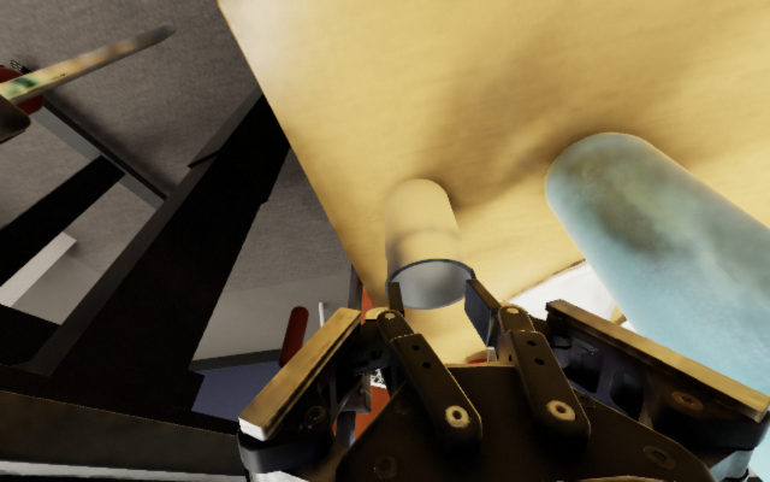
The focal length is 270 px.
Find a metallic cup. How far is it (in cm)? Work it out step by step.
Pixel: (440, 263)
Endpoints: (429, 180), (431, 309)
Apparent size = √((431 - 429)² + (309 - 180)²) = 129 px
Real size ≈ 9.4 cm
Distance from the camera = focal length × real size / apparent size = 270 × 9.4 / 129 = 19.7 cm
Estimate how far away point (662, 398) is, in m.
0.07
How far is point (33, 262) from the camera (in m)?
1.13
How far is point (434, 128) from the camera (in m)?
0.19
